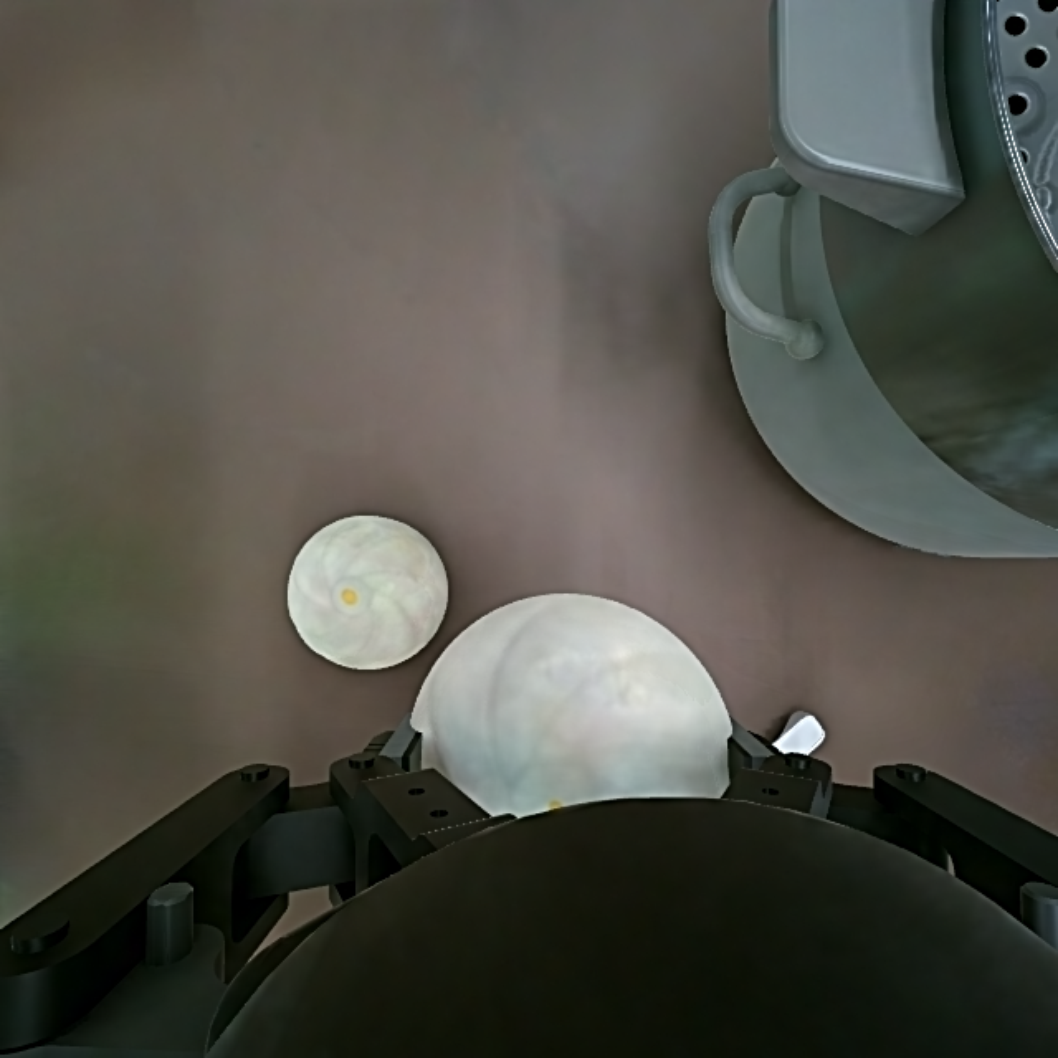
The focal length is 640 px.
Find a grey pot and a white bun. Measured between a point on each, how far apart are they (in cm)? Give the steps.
Grey pot: pixel (781, 258), depth ≈ 25.0 cm
White bun: pixel (347, 604), depth ≈ 30.4 cm
Offset in the image plane ≈ 23.4 cm
Depth offset = 30.4 − 25.0 = 5.4 cm
Straight-line distance = √(offset in the image plane² + depth offset²) = √(23.4² + 5.4²) = 24.0 cm
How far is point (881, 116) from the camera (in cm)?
15.1
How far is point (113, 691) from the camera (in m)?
0.355
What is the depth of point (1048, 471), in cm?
18.0
